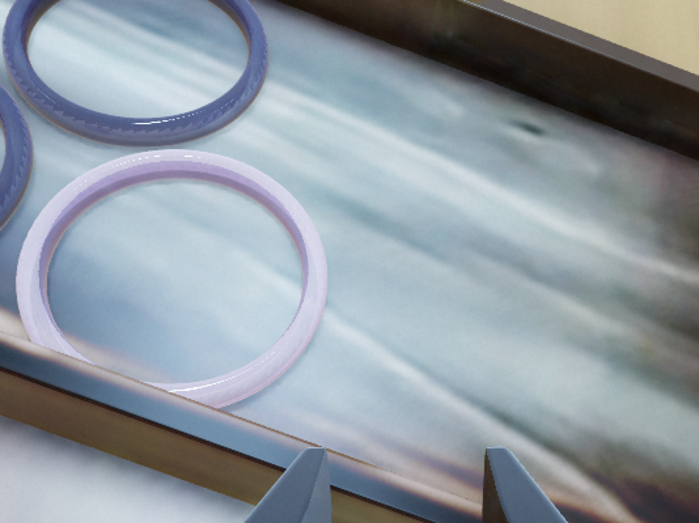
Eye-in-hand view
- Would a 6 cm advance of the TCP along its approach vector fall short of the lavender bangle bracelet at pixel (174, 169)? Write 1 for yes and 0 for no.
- 1
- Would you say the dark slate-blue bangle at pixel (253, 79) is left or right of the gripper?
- left
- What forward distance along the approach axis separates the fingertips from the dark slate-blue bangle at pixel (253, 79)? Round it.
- about 13 cm
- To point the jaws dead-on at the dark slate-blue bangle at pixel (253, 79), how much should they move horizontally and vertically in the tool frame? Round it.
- left: 4 cm, up: 2 cm
